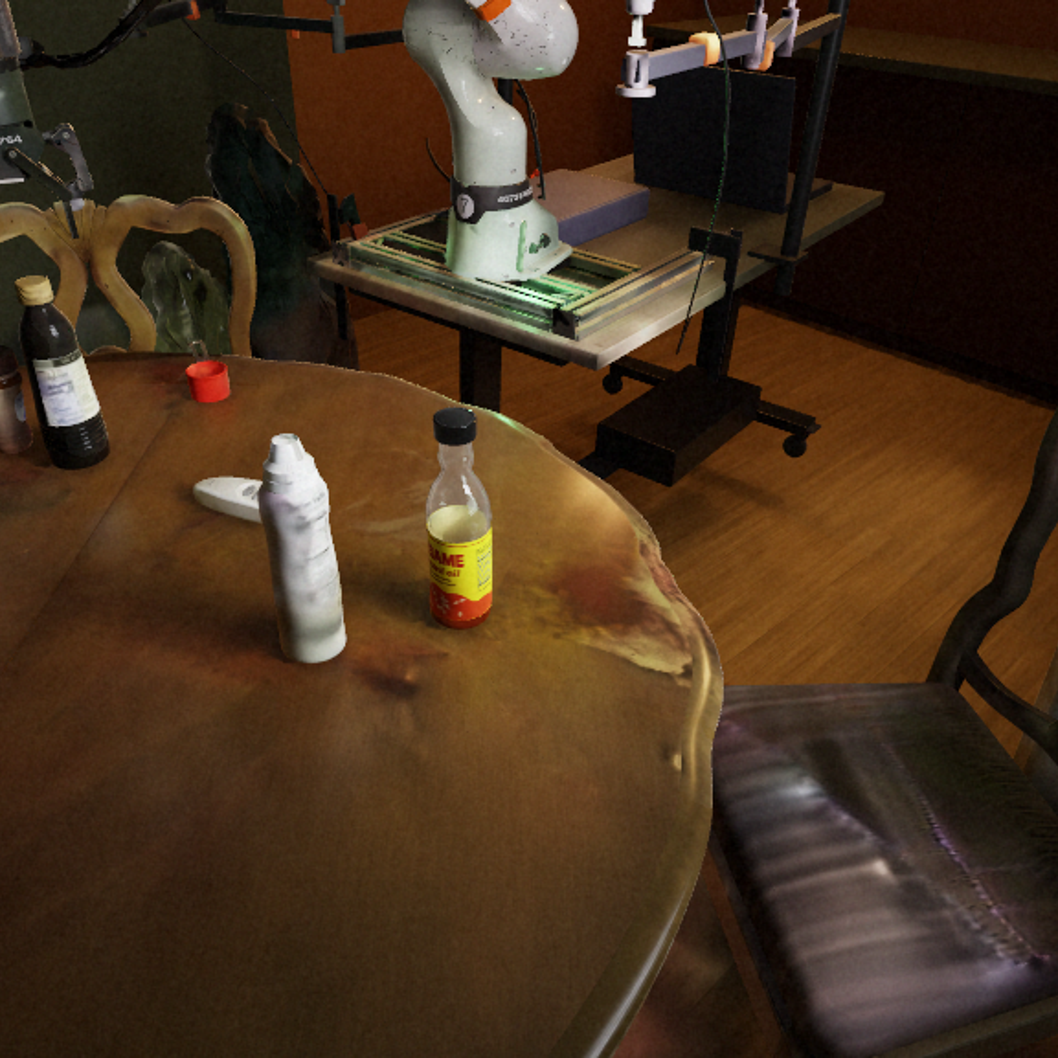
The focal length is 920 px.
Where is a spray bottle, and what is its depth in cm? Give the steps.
Position in the image: (303, 495)
Edge pixels: (268, 552), (332, 544)
Size in pixels = sqrt((332 - 268)^2 + (552 - 544)^2) = 64 px
True size ≈ 5.1 cm
Depth = focal length * true size / size in pixels = 920 * 5.1 / 64 = 73.3 cm
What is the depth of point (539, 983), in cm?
56.8
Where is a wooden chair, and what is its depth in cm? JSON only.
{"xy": [869, 812], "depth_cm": 99.8}
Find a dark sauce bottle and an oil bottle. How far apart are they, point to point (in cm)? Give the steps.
Dark sauce bottle: pixel (78, 439), depth ≈ 102.5 cm
Oil bottle: pixel (461, 529), depth ≈ 76.7 cm
Difference across the image ≈ 45.1 cm
Depth difference = 102.5 - 76.7 = 25.8 cm
Straight-line distance = sqrt(difference across the image^2 + depth difference^2) = sqrt(45.1^2 + 25.8^2) = 52.0 cm
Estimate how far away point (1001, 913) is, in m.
0.910
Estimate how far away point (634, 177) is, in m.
2.063
